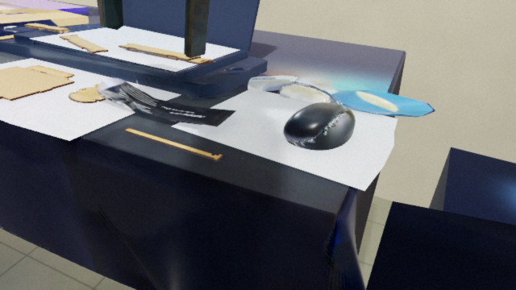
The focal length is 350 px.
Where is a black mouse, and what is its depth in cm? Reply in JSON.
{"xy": [319, 120], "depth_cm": 33.5}
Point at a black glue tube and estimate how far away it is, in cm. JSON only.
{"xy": [123, 91], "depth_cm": 40.6}
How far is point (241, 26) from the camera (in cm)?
58.3
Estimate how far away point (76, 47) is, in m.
0.518
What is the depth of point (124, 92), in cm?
40.5
